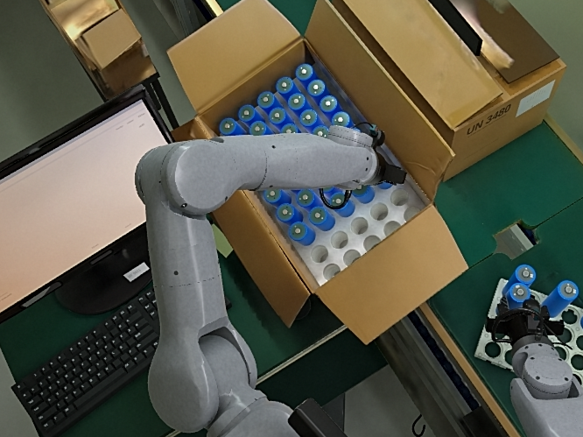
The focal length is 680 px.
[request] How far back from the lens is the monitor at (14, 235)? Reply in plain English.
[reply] I'd say 133 centimeters.
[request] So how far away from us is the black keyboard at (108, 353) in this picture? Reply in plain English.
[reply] The camera is 148 centimeters from the black keyboard at (108, 353).
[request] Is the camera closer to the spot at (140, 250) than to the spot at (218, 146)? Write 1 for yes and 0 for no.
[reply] 0
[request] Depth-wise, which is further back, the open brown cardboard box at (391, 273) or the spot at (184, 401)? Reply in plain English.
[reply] the open brown cardboard box at (391, 273)
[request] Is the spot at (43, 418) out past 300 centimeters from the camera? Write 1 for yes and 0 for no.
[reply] 0
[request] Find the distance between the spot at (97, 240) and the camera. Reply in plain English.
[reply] That's 143 centimeters.
